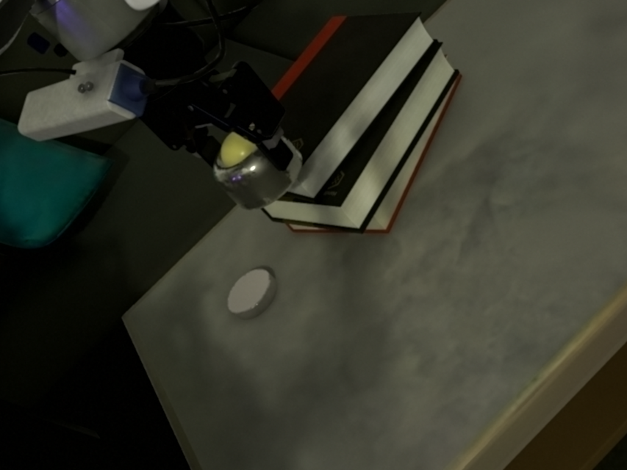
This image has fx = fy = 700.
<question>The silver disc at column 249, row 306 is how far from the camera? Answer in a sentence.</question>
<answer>The distance from the camera to the silver disc at column 249, row 306 is 0.804 meters.</answer>
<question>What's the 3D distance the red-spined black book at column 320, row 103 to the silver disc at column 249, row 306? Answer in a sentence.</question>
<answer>The real-world distance between the red-spined black book at column 320, row 103 and the silver disc at column 249, row 306 is approximately 0.243 meters.</answer>
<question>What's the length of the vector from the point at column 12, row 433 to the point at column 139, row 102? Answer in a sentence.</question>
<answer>The real-world distance between the point at column 12, row 433 and the point at column 139, row 102 is approximately 0.348 meters.</answer>
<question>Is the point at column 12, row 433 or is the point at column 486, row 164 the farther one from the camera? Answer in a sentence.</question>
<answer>Ranking the point at column 12, row 433 and the point at column 486, row 164 by depth, the farther comes out as the point at column 486, row 164.</answer>
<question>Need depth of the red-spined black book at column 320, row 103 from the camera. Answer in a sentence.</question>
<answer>The range from the camera to the red-spined black book at column 320, row 103 is 0.763 meters.</answer>
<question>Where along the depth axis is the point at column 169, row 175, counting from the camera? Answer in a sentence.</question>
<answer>The range from the camera to the point at column 169, row 175 is 1.242 meters.</answer>
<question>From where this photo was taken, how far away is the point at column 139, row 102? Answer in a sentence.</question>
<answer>Judging by eye, the point at column 139, row 102 is 0.465 meters from the camera.</answer>
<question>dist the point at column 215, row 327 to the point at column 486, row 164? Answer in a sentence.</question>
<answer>A string stretched from the point at column 215, row 327 to the point at column 486, row 164 would measure 0.369 meters.</answer>
